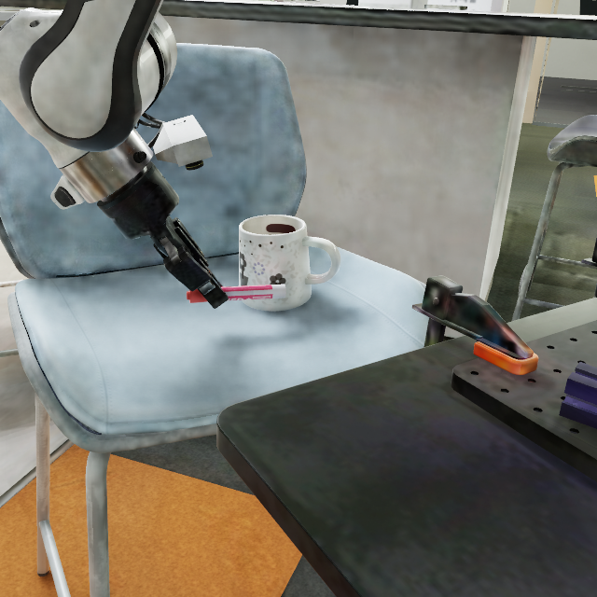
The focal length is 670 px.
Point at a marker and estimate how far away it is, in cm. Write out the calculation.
Location: (254, 290)
Edge pixels: (226, 293), (286, 291)
Apparent size = √((286 − 226)² + (293 − 291)²) = 60 px
Actual size ≈ 7.3 cm
Depth = focal length × actual size ÷ apparent size = 670 × 7.3 ÷ 60 = 81.5 cm
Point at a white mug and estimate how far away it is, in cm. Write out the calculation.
Location: (265, 254)
Edge pixels: (238, 263), (340, 263)
Apparent size = 340 − 238 = 102 px
Actual size ≈ 13.2 cm
Depth = focal length × actual size ÷ apparent size = 670 × 13.2 ÷ 102 = 86.7 cm
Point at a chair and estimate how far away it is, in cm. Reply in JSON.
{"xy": [573, 145], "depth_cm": 186.9}
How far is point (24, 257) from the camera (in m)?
0.925
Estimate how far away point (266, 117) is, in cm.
106.1
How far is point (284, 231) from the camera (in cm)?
91.6
